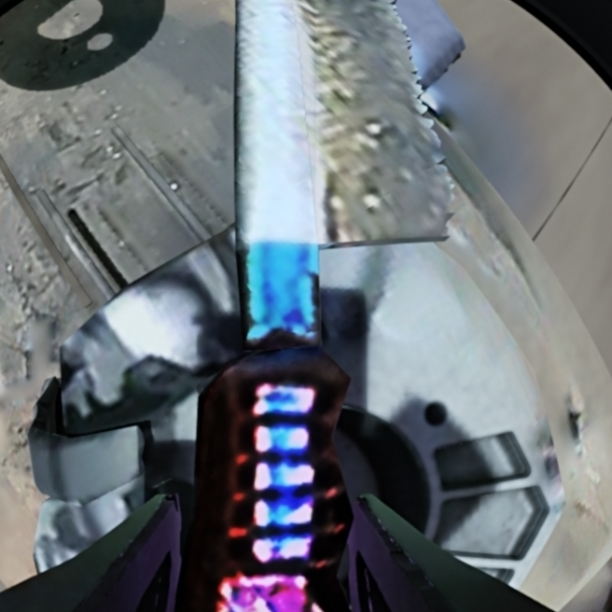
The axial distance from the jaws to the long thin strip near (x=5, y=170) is 0.226 m.
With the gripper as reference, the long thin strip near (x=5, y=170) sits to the left.
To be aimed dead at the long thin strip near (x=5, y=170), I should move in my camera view up.
